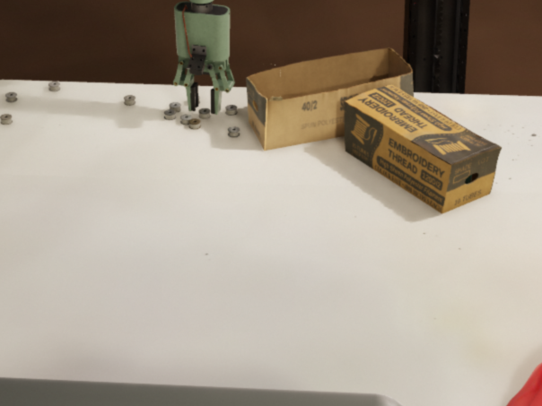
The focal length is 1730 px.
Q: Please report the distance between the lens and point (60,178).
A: 3.01 m
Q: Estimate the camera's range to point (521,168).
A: 3.02 m
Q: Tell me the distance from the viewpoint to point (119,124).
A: 3.17 m
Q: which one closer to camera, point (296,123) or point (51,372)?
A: point (51,372)
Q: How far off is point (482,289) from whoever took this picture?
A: 2.72 m
